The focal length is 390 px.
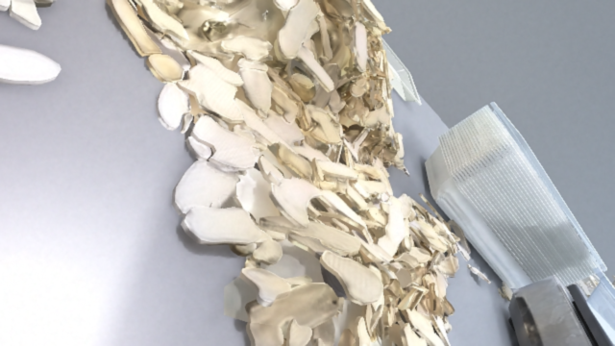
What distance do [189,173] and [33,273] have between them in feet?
0.260

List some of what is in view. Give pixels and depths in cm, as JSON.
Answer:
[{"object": "mushroom slice", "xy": [315, 68], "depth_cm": 28.7}]

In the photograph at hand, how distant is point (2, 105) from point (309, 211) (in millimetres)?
147

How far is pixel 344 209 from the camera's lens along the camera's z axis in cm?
25.8

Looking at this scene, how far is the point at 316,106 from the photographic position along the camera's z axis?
31.9 centimetres

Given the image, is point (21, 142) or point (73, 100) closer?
point (21, 142)

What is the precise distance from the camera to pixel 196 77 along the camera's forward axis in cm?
22.4

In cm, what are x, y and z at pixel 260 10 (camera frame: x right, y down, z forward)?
(-3.2, -11.1, 26.5)

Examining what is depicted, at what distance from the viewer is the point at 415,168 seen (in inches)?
21.93

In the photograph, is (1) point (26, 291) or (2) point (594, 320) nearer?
(1) point (26, 291)

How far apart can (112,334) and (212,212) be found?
0.213 feet

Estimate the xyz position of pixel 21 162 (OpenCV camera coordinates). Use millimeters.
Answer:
(-93, -3, 126)

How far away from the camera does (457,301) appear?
0.369 metres

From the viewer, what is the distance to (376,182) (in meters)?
0.343

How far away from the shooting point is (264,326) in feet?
0.514

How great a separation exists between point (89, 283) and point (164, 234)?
0.036 meters

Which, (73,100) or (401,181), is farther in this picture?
(401,181)

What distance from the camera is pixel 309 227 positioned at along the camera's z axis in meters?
0.203
